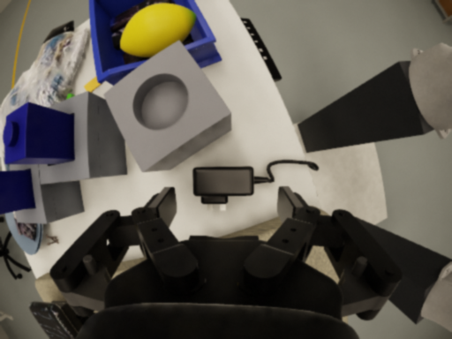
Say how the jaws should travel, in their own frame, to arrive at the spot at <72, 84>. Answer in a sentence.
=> The TCP reaches the spot at <72, 84> after a tool-frame translation of 26.1 centimeters to the left, 13.1 centimeters up and 13.2 centimeters forward.
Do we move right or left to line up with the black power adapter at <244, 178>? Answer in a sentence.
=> In the photo, the black power adapter at <244, 178> is found to the right of the gripper.
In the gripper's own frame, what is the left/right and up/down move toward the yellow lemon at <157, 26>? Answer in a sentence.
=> To center the yellow lemon at <157, 26> on the tool axis, the gripper moves 7.3 centimeters to the left and 15.9 centimeters up.
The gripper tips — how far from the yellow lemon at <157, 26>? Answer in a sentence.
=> From the fingertips, the distance to the yellow lemon at <157, 26> comes to 18.4 centimeters.
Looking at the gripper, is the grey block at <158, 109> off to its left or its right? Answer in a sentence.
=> With the gripper as reference, the grey block at <158, 109> sits to the left.
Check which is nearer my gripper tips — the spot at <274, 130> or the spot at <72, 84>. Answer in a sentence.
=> The fingertips lie closer to one of the spot at <274, 130> and the spot at <72, 84>: the spot at <274, 130>.
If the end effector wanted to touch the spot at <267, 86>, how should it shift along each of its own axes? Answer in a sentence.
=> The move that takes the tool tip to the spot at <267, 86>, in its own frame, is 5.1 centimeters to the right, 9.8 centimeters up and 11.9 centimeters forward.
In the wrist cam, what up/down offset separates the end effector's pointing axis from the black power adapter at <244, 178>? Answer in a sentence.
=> In the gripper's frame, the black power adapter at <244, 178> sits relative to its pointing line, up or down, at 0.1 centimeters up.
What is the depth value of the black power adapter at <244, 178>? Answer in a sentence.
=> The black power adapter at <244, 178> sits 19.0 centimeters from the camera.
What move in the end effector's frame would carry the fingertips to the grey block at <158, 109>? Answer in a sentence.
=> In the end effector's own frame, reaching the grey block at <158, 109> takes a move of 6.7 centimeters to the left, 6.7 centimeters up and 4.9 centimeters forward.
